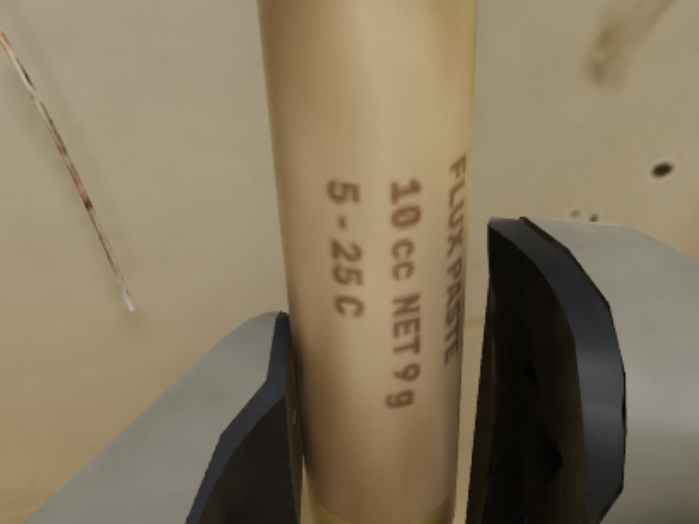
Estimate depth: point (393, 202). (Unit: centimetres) About 7.0 cm.
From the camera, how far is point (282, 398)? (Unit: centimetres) About 7.8 cm.
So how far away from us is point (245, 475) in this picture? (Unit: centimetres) About 7.6 cm.
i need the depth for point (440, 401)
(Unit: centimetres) About 8.6 cm.
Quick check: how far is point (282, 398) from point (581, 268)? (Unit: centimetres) About 3.2 cm.
